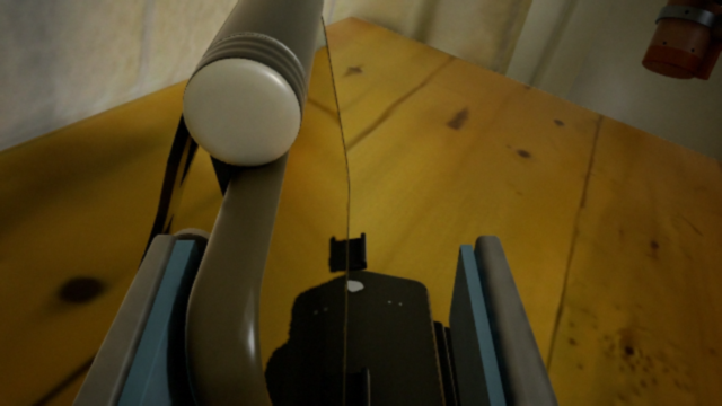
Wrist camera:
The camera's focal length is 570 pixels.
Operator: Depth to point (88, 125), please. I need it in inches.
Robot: 12.2 in
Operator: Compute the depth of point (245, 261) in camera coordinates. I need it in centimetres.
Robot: 8.5 cm
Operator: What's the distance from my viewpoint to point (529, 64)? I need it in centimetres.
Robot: 102.2 cm
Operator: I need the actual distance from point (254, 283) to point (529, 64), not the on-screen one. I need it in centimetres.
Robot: 102.5 cm
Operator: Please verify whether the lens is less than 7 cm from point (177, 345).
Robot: no
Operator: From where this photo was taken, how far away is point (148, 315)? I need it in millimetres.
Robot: 84 mm
